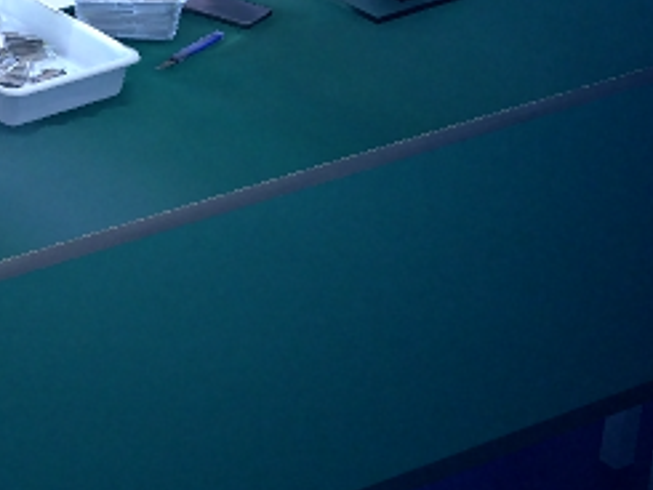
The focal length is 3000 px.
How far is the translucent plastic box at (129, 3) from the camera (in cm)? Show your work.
True span ≈ 16.3 cm
Opposite edges: (74, 3), (183, 3)
Apparent span = 183 − 74 = 109 px
Depth = focal length × true span / apparent span = 3000 × 16.3 / 109 = 448.6 cm
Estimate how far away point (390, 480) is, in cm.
346.3
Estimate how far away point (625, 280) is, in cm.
390.1
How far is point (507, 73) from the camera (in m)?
4.461
